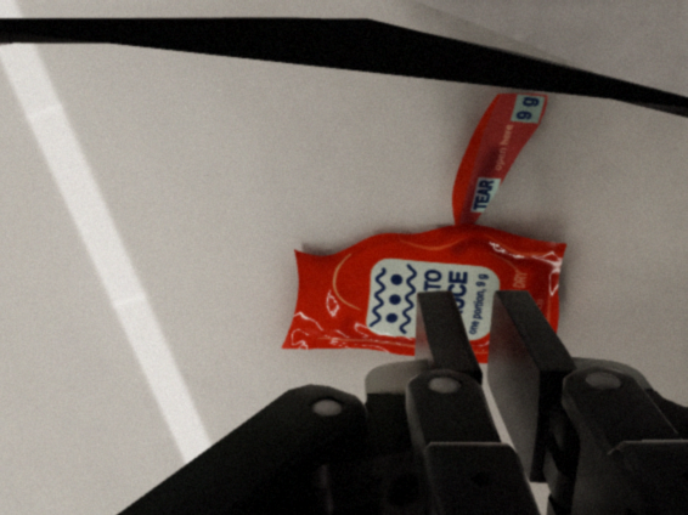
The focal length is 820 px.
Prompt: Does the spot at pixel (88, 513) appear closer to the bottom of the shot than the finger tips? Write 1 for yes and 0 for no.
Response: 1

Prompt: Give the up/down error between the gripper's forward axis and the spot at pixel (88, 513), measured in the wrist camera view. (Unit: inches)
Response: down: 3.1

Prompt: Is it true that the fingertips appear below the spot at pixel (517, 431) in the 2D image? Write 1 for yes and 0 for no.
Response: 0

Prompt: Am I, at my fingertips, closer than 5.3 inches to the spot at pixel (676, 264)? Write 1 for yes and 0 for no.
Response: 1

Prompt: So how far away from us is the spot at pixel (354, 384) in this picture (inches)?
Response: 8.7

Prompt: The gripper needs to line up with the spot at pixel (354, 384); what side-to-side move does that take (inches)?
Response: left: 0.8

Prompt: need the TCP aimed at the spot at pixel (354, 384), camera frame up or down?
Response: down

